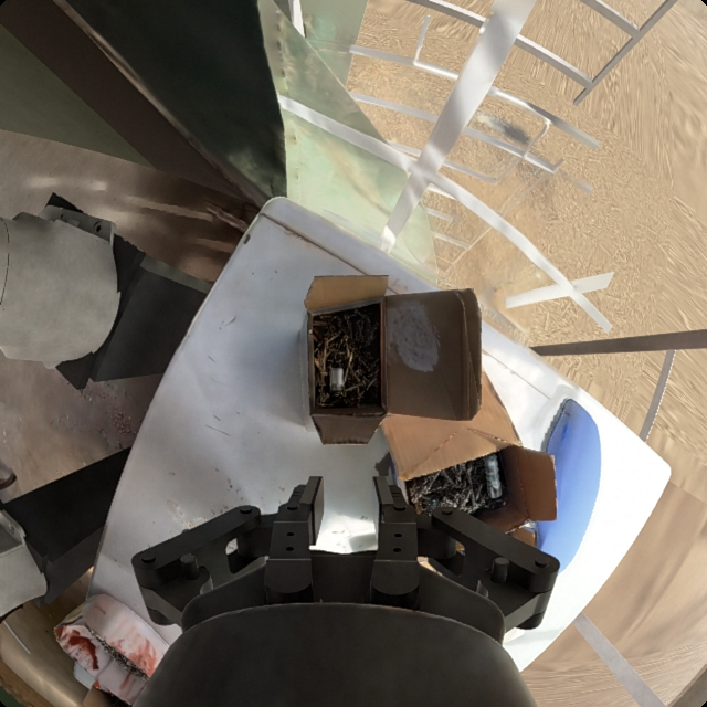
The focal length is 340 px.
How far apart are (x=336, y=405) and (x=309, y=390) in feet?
0.113

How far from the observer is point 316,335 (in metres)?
0.280

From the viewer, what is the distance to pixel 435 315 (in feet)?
0.762

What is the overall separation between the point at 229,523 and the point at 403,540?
0.064m

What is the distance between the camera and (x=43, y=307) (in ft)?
0.666

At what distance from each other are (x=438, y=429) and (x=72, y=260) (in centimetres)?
36.2

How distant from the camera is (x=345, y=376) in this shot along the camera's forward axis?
0.273m

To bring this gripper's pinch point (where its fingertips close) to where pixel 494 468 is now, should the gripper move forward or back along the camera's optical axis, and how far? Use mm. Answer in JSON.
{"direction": "forward", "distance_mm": 108}

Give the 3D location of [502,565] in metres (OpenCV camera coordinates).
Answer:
(0.044, 0.063, 0.082)

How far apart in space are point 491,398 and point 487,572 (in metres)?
0.209

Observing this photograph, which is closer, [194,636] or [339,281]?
[194,636]

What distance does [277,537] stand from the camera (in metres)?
0.095

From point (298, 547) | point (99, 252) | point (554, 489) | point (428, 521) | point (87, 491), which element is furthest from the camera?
point (87, 491)

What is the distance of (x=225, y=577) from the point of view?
99 millimetres

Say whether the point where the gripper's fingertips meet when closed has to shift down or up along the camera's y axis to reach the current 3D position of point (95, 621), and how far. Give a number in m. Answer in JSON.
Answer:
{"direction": "down", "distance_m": 0.267}

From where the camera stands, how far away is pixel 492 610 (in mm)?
64

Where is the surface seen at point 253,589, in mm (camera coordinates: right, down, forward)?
(-27, 64, 75)

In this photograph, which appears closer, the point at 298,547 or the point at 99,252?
the point at 298,547

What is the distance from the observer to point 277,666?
29 mm

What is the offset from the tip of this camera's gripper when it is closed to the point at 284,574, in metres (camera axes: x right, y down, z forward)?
(-0.014, -0.019, -0.093)

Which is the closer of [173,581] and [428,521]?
[173,581]

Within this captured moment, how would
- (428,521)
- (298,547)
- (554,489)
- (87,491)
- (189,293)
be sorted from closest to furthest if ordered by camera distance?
1. (298,547)
2. (428,521)
3. (554,489)
4. (189,293)
5. (87,491)

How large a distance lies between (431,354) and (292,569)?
18.0cm

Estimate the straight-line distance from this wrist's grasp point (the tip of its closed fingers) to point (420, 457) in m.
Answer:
0.114

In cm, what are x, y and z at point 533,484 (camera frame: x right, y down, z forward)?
(14.8, 10.8, 24.0)

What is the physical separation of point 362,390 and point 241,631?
235 mm

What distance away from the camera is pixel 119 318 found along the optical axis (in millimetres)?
304
